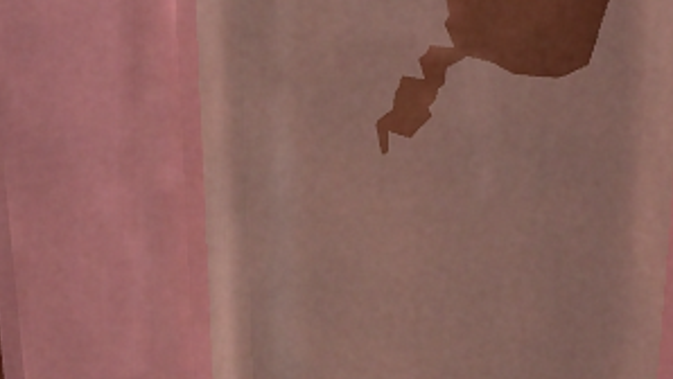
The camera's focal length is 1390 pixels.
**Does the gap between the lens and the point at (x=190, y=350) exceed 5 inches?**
no

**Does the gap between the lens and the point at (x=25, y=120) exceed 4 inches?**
no

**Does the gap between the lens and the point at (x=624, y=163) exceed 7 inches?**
no

